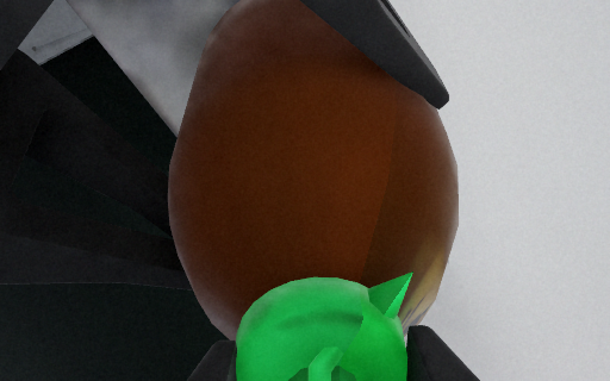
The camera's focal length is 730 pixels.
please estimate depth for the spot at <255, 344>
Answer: 10.6 cm
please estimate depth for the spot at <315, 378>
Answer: 10.2 cm
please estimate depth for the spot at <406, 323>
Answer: 12.6 cm
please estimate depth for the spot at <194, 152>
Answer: 13.7 cm
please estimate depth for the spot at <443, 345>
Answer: 9.8 cm
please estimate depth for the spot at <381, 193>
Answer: 12.2 cm
